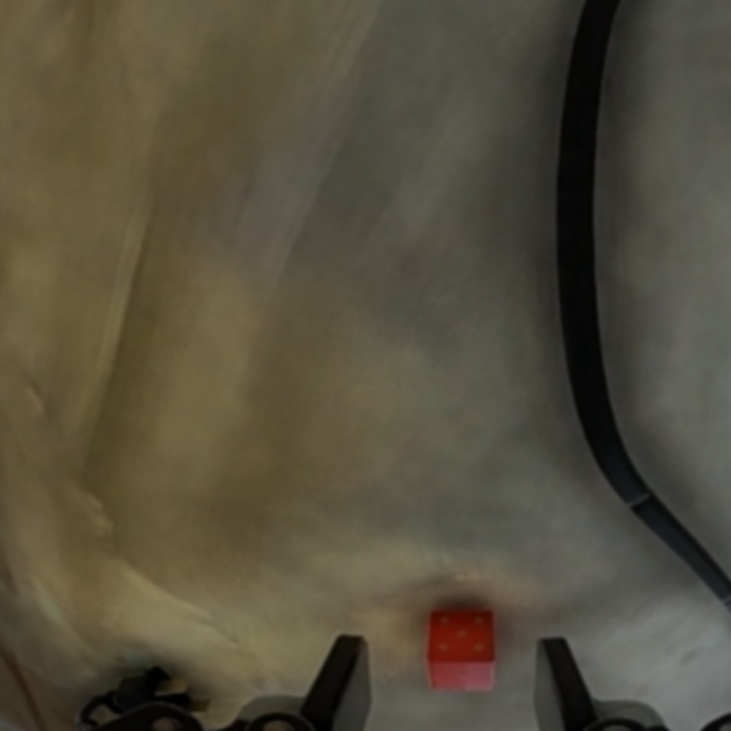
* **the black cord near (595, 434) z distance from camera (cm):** 6.8
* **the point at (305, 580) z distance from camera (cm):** 11.5
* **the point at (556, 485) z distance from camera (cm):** 8.6
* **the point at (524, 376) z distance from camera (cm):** 7.8
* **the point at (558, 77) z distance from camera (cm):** 6.4
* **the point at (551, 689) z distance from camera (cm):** 8.4
